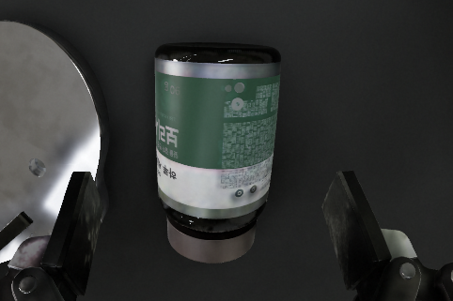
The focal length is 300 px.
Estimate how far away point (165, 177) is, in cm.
14.9
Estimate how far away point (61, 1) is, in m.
0.175
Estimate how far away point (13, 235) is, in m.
0.203
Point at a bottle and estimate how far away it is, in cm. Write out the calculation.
Position in the image: (206, 163)
Edges: (156, 138), (275, 138)
Apparent size = 275 - 156 = 119 px
Physical size ≈ 5.8 cm
Distance = focal length · physical size / apparent size = 300 · 5.8 / 119 = 14.6 cm
